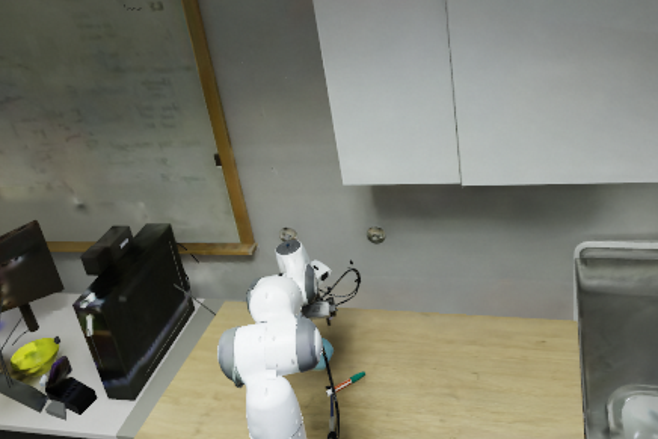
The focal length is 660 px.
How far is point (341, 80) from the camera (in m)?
1.992
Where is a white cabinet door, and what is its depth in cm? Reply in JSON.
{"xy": [548, 71], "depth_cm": 184.6}
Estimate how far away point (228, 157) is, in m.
2.552
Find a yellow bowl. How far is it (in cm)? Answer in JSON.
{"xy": [24, 358], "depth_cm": 249.6}
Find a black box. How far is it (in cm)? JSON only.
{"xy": [132, 326], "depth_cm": 225.5}
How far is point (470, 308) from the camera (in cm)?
264.6
